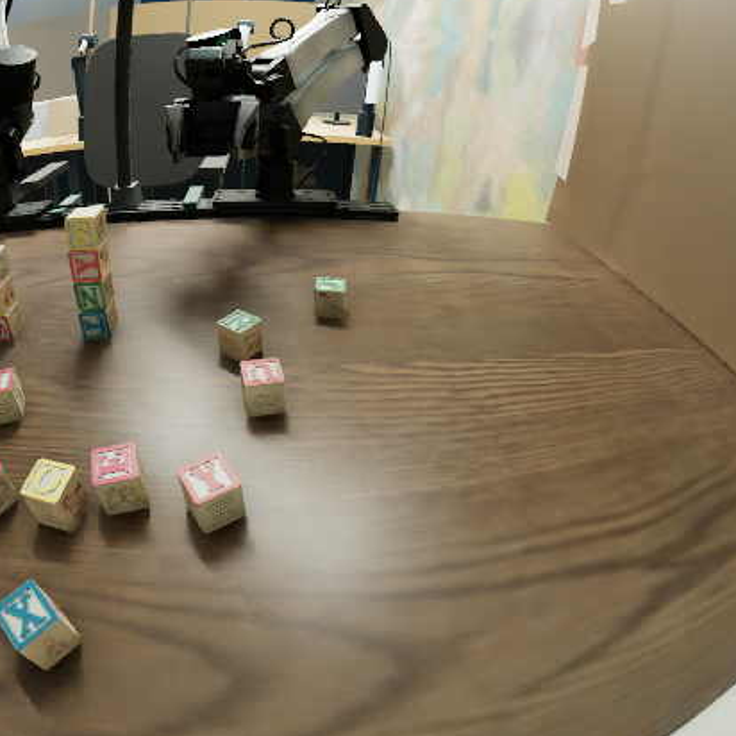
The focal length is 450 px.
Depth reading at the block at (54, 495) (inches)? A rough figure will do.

8 inches

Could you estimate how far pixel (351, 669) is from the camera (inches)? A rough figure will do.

8 inches

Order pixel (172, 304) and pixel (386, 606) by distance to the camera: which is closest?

pixel (386, 606)

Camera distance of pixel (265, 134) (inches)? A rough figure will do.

23 inches

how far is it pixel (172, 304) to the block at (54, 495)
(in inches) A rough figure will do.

11 inches

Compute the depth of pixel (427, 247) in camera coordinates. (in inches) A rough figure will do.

26 inches

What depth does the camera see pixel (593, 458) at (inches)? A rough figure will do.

13 inches

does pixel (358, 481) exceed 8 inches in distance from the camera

yes

